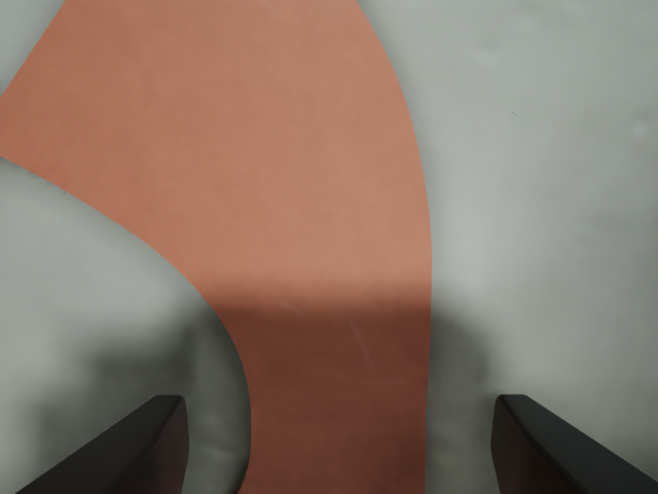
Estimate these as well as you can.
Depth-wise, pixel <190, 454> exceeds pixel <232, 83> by 0.9 inches.
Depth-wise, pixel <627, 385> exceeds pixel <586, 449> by 1.1 inches.
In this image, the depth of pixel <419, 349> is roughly 3.7 inches.
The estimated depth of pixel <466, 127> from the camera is 3.4 inches.
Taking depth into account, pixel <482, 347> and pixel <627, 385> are 1.0 inches apart.
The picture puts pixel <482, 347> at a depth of 3.8 inches.
